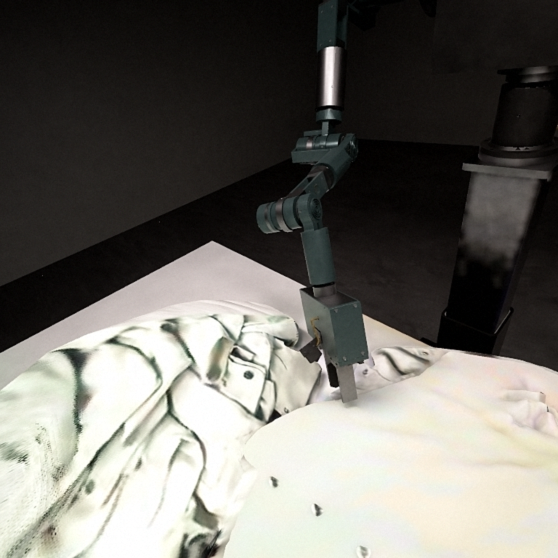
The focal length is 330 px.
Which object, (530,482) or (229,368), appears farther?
(229,368)

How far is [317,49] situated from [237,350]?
66.0 centimetres

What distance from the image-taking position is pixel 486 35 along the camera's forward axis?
1.772 ft

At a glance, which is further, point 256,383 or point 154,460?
point 256,383

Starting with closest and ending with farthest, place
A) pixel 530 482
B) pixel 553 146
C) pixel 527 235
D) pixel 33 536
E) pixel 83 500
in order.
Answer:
pixel 530 482 < pixel 33 536 < pixel 83 500 < pixel 553 146 < pixel 527 235

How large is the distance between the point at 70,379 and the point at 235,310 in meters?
0.308

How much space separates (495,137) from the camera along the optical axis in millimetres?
635

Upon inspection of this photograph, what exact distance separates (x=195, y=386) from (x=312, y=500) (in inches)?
9.63

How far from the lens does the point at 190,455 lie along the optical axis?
0.470 m

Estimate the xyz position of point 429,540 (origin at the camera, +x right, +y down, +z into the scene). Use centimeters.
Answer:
(15.1, 26.3, 32.8)

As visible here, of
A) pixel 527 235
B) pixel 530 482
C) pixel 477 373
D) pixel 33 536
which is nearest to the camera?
pixel 530 482

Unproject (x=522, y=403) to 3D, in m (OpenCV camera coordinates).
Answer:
(0.343, 0.175, 0.460)

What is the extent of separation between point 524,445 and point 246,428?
1.243 ft

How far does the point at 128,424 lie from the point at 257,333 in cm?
25.9

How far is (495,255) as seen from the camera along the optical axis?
0.725 metres

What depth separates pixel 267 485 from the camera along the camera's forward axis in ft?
1.426

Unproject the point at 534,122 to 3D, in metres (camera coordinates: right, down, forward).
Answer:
(0.452, -0.277, 0.578)

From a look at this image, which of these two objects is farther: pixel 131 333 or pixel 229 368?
pixel 131 333

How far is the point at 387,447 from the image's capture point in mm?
439

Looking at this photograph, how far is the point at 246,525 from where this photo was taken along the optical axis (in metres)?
0.396

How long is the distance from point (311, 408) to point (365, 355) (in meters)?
0.148

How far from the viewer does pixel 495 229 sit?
0.699 m

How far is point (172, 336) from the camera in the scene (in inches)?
23.04
